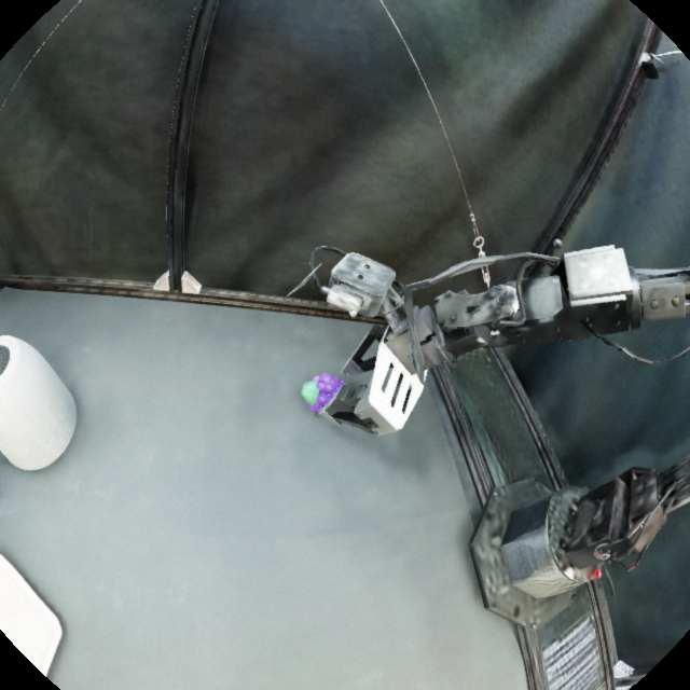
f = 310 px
Estimate depth: the surface at (519,231).
Options: 0.941 m | 0.465 m
0.465 m
Estimate depth: the surface at (343,524).
Options: 0.192 m | 0.286 m
0.286 m
Estimate depth: the surface at (170,432).
Options: 0.583 m | 0.076 m | 0.149 m | 0.295 m
0.295 m
